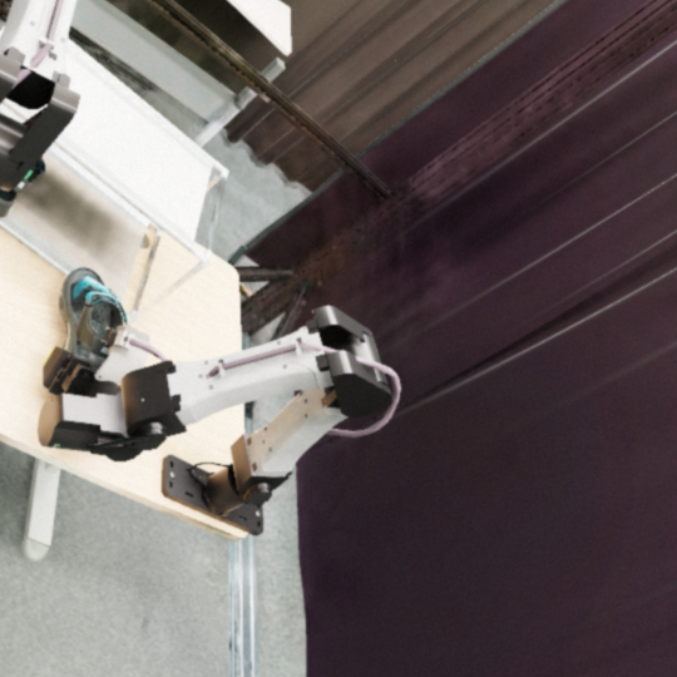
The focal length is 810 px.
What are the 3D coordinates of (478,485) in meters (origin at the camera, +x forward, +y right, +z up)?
(2.114, 0.374, -0.387)

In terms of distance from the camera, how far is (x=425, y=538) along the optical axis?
7.030 feet

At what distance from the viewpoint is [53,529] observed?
1698 mm

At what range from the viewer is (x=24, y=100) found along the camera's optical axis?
647mm

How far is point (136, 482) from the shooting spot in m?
1.11

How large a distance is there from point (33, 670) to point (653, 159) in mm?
2101

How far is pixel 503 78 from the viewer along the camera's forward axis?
2520mm

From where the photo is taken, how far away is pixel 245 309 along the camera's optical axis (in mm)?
2660

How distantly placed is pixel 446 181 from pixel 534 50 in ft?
1.91

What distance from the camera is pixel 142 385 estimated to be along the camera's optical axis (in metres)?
0.90

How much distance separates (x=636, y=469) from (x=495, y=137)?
0.97 meters

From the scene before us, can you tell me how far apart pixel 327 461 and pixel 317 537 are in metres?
0.26

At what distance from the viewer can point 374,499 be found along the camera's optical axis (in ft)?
7.57

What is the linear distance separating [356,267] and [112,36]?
1162 millimetres

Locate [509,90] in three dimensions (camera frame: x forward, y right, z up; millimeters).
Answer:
(2540, 573, 798)

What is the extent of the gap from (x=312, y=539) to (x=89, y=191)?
1.36 metres

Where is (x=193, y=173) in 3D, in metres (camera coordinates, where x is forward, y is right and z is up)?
(1.295, -0.234, 0.270)

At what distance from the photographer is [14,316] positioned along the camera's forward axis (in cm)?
108.0
